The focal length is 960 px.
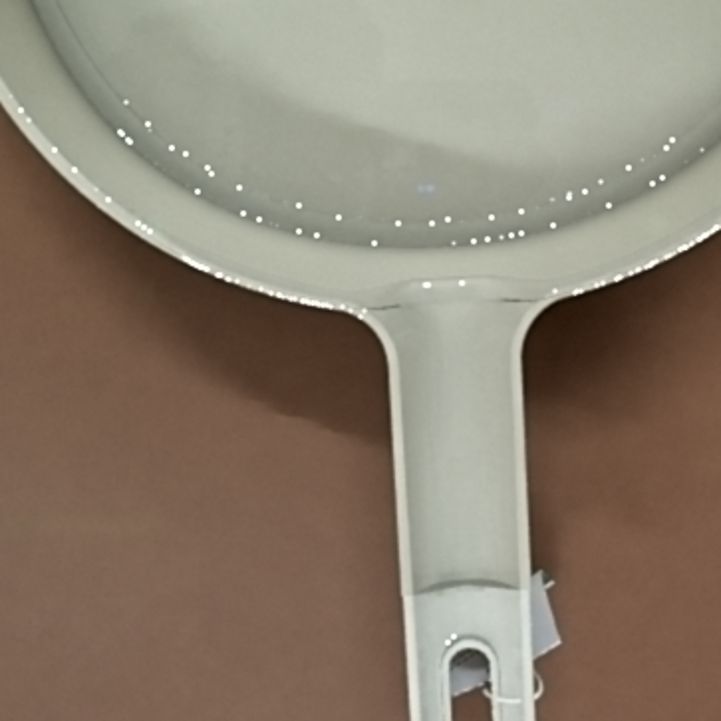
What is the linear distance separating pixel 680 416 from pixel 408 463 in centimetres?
11.0

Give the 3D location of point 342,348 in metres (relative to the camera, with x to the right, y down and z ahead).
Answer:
(-0.005, -0.003, 0.287)

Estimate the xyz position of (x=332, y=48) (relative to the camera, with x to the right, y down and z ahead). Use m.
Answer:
(-0.007, -0.081, 0.267)

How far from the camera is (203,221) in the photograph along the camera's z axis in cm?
24.8

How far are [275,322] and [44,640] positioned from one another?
0.435ft

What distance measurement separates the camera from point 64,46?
0.884 feet

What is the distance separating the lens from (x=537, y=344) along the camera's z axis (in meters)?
0.283

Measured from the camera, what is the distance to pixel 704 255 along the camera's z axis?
0.902 ft

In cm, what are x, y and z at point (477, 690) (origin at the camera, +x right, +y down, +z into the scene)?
(3.9, 11.1, 30.8)

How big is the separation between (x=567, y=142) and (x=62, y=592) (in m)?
0.207

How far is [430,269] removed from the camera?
0.240 meters

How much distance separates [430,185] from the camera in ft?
0.893

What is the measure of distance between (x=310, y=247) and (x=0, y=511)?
133 mm

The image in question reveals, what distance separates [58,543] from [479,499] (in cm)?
15.2

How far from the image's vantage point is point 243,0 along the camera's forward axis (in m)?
0.266

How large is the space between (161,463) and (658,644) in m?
0.171

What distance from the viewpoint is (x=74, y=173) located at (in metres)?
0.220

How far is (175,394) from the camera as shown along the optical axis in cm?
29.3
